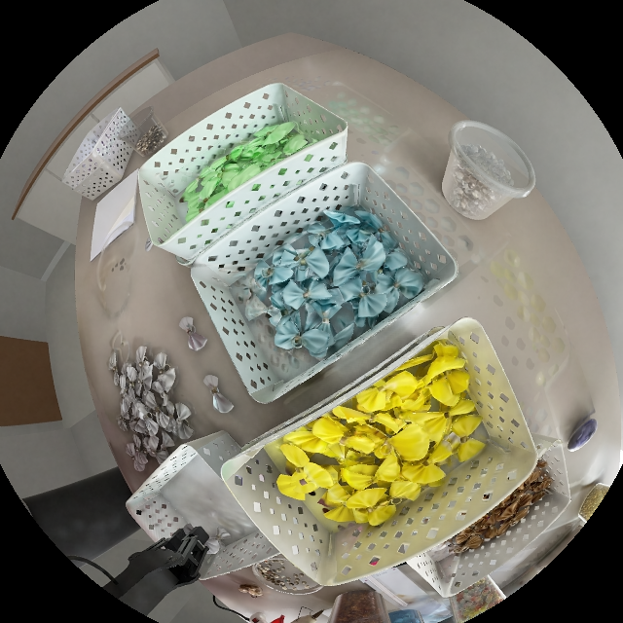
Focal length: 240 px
Is the camera closer to the surface at (x=403, y=385) than to the surface at (x=167, y=488)? Return JSON. -> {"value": true}
So how far away from us is the white basket at (x=547, y=440) in this picture? Answer in cm. No need to be exact. Return JSON. -> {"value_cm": 12}
How far does the camera sit from the surface at (x=322, y=315)? Answer in cm. No need to be exact. Return JSON. -> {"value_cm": 21}
The surface at (x=414, y=410) is less than 7.2 centimetres from camera, true? Return JSON. -> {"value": false}
Need depth of the surface at (x=483, y=400) from the camera. Answer in cm. No need to be exact. Return JSON. -> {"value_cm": 14}
